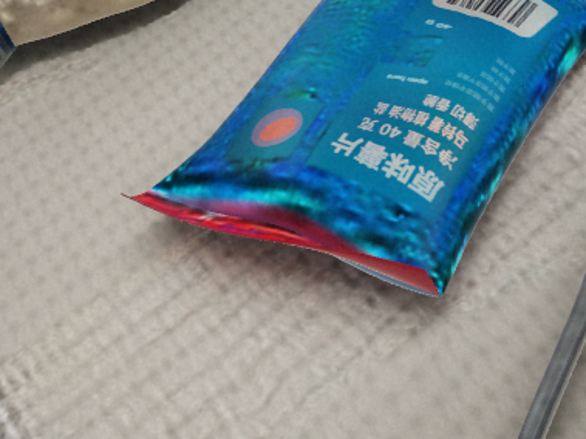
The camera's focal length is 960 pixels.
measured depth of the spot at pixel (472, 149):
12.7 inches.
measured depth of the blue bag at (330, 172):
12.8 inches.
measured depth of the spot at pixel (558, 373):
10.8 inches.
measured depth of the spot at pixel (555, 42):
13.8 inches.
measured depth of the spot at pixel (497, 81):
13.1 inches.
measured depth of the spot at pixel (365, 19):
14.3 inches.
